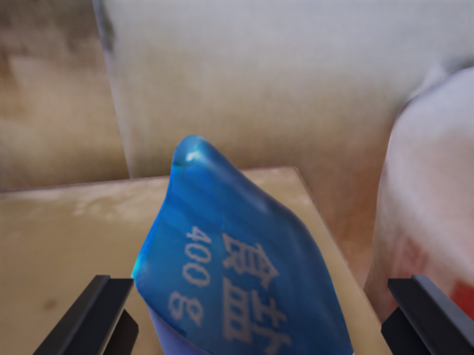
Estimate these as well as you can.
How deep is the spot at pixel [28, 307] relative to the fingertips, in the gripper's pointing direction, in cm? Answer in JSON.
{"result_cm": 4.1}

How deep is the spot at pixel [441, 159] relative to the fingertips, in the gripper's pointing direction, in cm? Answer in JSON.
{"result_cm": 13.8}

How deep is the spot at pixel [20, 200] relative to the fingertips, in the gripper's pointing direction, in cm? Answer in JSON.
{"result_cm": 12.5}

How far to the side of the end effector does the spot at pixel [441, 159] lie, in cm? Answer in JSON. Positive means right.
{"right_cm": 13.8}

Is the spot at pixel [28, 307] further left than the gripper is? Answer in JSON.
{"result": true}

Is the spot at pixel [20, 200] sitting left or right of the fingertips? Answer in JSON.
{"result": "left"}

